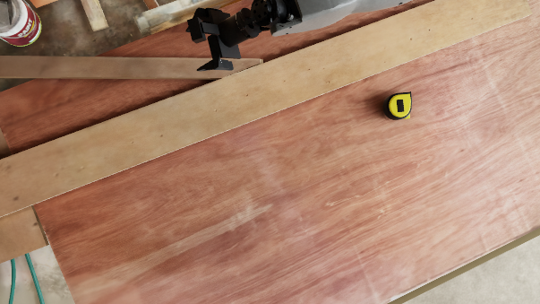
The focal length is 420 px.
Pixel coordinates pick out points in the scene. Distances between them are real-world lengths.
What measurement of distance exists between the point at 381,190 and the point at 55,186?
2.623 ft

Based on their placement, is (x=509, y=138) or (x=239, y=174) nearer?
(x=239, y=174)

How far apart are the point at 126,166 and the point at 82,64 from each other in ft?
0.870

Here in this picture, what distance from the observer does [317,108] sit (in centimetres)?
107.4

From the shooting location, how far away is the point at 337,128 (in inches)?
42.51

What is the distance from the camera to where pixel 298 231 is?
1056 millimetres

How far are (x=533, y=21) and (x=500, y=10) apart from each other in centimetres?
11.4

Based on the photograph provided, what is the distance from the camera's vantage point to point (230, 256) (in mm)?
1030

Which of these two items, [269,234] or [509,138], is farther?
[509,138]

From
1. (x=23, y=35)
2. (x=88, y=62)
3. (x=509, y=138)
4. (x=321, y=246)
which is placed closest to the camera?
(x=88, y=62)

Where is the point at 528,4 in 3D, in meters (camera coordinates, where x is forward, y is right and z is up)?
(1.169, 0.712, 0.407)

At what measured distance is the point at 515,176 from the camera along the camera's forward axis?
1.145 metres

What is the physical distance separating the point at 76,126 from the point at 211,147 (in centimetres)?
32.7

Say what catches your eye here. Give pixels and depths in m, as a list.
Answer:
- light brown wooden board (10,217): 0.961 m

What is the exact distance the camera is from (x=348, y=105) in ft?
3.564

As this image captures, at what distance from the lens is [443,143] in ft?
3.672

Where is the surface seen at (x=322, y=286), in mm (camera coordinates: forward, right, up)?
(1060, 132, -338)

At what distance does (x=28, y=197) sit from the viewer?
0.951 m
